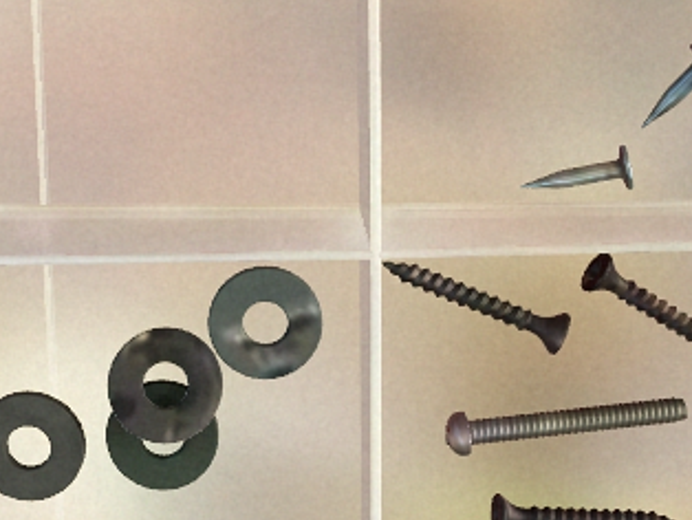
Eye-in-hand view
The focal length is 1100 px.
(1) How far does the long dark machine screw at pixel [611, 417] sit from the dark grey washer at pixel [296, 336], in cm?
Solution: My estimate is 4.6 cm.
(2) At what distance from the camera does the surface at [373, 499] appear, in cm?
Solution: About 13.9 cm.
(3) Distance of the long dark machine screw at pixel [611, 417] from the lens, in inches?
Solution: Maybe 6.3 in.
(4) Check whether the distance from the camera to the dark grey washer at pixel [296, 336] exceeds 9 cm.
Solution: yes
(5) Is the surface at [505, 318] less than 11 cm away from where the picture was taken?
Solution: no
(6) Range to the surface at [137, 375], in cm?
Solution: It's 15.6 cm away.
